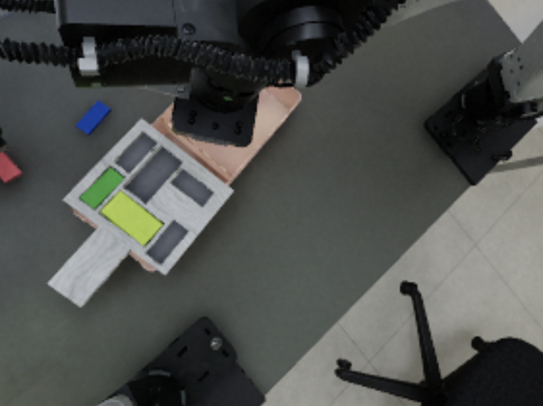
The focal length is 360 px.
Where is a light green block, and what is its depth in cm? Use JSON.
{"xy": [134, 217], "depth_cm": 39.1}
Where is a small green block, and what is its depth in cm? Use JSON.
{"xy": [101, 194], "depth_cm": 38.8}
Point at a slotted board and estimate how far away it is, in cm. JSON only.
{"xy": [174, 182], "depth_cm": 41.5}
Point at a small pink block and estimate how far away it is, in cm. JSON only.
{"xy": [4, 171], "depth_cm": 43.6}
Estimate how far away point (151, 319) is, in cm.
45.5
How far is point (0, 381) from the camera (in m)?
0.408
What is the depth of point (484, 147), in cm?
60.5
